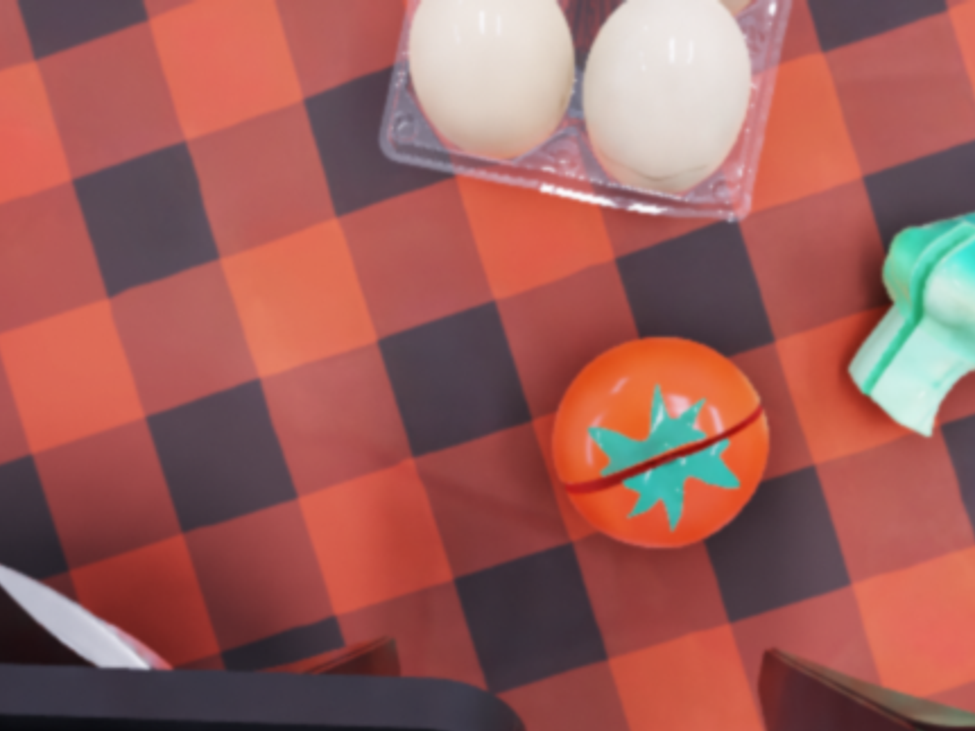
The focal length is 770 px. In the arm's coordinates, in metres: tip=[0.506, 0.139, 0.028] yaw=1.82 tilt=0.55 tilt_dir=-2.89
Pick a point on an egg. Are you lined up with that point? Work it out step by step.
Egg: at (675, 125)
Where the gripper would land: (581, 561)
Error right in the image ≈ 0.021 m
Error up in the image ≈ 0.119 m
Image right, in the arm's axes = (cos(yaw), sin(yaw)) = (cos(1.82), sin(1.82)) = (-0.247, 0.969)
Image up, in the arm's axes = (-sin(yaw), cos(yaw)) = (-0.969, -0.247)
Move = error right * image right + error up * image up = 0.021 * (-0.247, 0.969) + 0.119 * (-0.969, -0.247) = (-0.120, -0.009) m
Target = tip + move = (0.506, 0.139) + (-0.120, -0.009) = (0.386, 0.130) m
Length of the move = sqrt((-0.120)^2 + (-0.009)^2) = 0.120 m
Lined up (within 0.02 m)? 0.120 >= 0.02, so no
